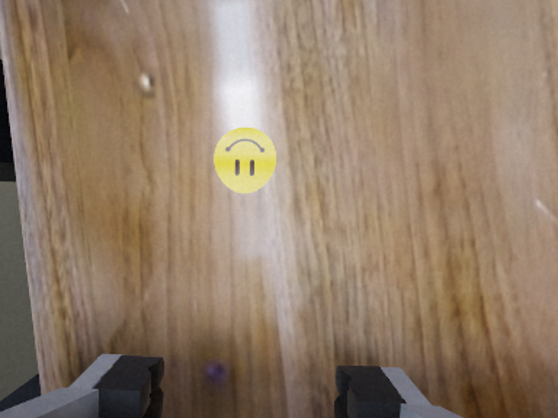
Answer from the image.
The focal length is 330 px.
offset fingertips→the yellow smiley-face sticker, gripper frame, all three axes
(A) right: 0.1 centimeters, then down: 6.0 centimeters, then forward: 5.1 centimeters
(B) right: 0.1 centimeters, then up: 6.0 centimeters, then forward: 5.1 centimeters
(B) right: 0.1 centimeters, then up: 6.0 centimeters, then forward: 5.1 centimeters
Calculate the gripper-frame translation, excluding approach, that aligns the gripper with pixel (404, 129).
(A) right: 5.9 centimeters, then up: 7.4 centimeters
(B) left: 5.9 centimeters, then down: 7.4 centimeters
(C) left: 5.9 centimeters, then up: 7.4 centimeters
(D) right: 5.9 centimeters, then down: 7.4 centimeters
(A) right: 5.9 centimeters, then up: 7.4 centimeters
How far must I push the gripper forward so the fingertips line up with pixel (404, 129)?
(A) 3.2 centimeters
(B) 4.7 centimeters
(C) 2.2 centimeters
(B) 4.7 centimeters
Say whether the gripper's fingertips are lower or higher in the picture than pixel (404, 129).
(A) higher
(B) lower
(B) lower
